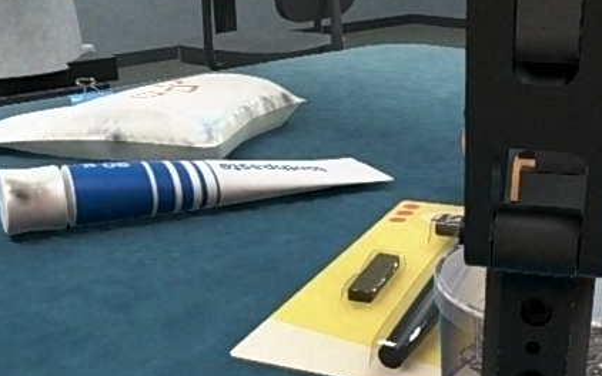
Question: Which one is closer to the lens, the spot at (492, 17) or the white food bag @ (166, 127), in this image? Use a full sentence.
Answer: Out of the spot at (492, 17) and the white food bag @ (166, 127), closest to the camera is the spot at (492, 17).

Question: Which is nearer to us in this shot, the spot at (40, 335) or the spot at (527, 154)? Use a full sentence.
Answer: Comparing how far the spot at (40, 335) and the spot at (527, 154) are from the camera, the nearer is the spot at (527, 154).

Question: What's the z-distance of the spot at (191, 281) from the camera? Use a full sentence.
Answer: The photo places the spot at (191, 281) at a depth of 35.9 cm.

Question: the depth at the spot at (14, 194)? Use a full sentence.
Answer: The photo places the spot at (14, 194) at a depth of 40.2 cm.

